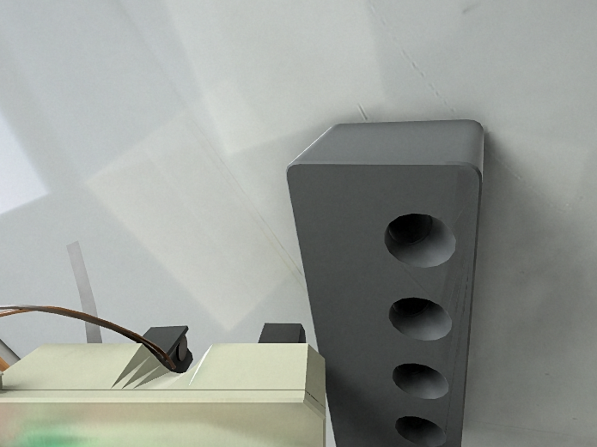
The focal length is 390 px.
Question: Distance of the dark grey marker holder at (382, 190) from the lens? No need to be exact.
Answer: About 9 cm from the camera.

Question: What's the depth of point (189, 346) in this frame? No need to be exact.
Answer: Around 23 cm.

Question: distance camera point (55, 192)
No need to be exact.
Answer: It's 20 cm away.

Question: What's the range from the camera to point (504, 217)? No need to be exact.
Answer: 12 cm.

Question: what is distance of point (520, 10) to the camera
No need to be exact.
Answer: Approximately 9 cm.

